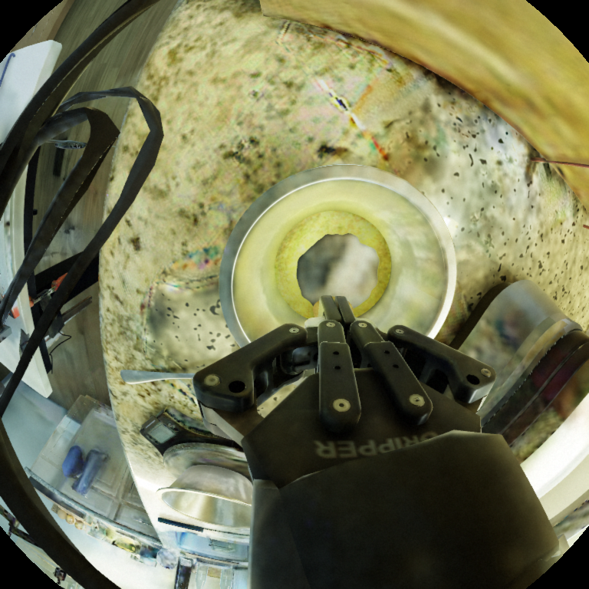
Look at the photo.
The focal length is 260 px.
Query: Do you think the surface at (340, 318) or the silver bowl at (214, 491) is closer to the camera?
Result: surface at (340, 318)
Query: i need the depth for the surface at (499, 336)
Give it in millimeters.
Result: 155
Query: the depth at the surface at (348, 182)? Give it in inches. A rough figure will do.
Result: 5
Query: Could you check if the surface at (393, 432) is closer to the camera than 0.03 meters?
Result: nope
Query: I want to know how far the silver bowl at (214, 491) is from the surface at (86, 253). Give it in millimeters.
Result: 264
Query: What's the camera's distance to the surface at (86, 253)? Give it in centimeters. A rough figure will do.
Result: 4
